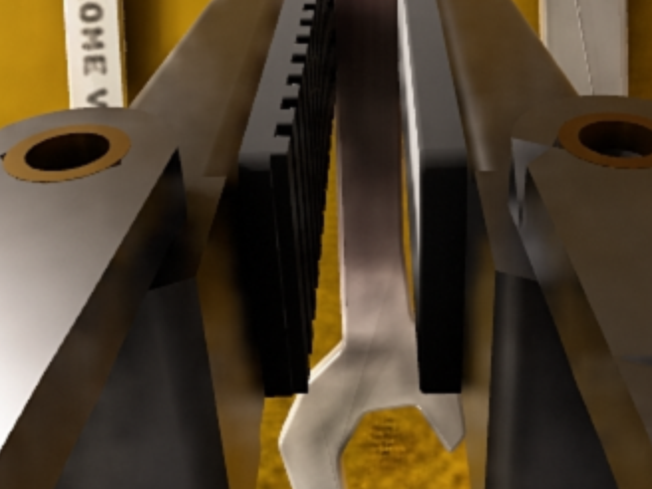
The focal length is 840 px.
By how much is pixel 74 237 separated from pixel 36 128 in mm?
12

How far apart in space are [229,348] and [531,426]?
0.057ft

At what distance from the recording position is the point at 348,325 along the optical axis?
0.12 metres

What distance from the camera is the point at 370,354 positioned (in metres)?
0.12

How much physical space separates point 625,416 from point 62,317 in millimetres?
20

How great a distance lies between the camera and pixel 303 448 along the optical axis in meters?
0.12

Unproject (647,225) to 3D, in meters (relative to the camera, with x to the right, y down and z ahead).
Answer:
(0.013, -0.001, 0.034)

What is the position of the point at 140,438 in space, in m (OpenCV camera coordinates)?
(-0.009, 0.010, 0.046)

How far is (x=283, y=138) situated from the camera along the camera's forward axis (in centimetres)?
5.4

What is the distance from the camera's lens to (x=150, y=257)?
3.9 centimetres

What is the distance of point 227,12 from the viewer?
0.07 meters

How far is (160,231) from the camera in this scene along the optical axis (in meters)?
0.04

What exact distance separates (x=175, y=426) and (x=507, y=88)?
31 millimetres

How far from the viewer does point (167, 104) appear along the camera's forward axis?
2.27 inches

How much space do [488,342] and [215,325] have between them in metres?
0.01

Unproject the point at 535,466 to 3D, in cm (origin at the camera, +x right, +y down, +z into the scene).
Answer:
(1.1, 1.2, 4.6)

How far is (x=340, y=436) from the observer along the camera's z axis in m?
0.12
